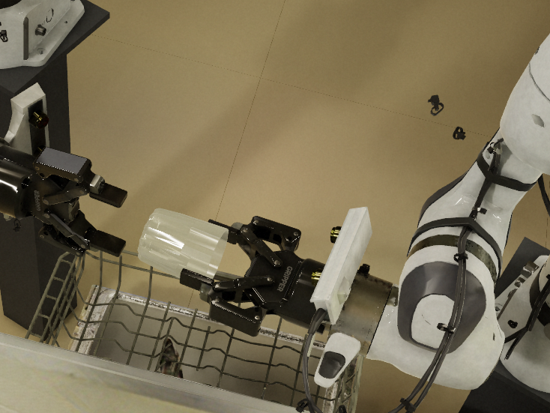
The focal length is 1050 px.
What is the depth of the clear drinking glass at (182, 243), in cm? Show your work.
True size ≈ 6.8 cm
Edges: (172, 274), (191, 216)
Apparent size = √((191 - 172)² + (274 - 216)²) = 61 px
Distance from the camera = focal length × true size / apparent size = 1050 × 6.8 / 61 = 117.0 cm
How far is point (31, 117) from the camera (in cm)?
122.0
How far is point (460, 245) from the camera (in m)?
1.05
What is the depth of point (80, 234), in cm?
122.3
